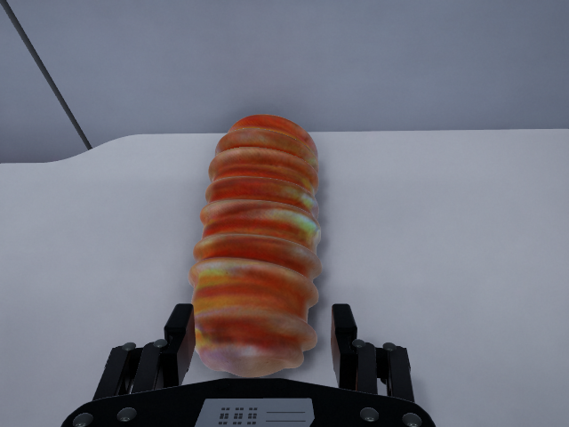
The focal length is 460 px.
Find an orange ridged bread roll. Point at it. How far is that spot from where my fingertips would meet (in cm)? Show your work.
Where the fingertips would meet: at (263, 326), depth ≈ 17.9 cm
Orange ridged bread roll: at (236, 271), depth ≈ 21.5 cm
Ahead = object depth - fingertip depth = 21.5 - 17.9 = 3.6 cm
Right of the fingertips ≈ -1.4 cm
Down from the fingertips ≈ -1.7 cm
Straight-line distance = √(ahead² + right² + down²) = √(3.6² + (-1.4)² + (-1.7)²) = 4.2 cm
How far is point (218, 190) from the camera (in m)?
0.246
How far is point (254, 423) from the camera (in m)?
0.110
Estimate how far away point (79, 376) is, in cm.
23.1
